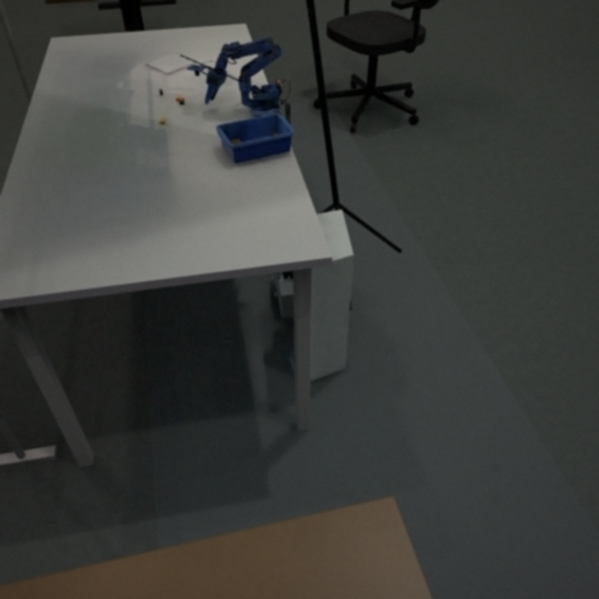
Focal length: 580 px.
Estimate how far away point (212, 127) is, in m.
1.80
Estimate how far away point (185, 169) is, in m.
1.62
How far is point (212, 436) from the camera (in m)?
1.85
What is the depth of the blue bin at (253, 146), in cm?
168.4
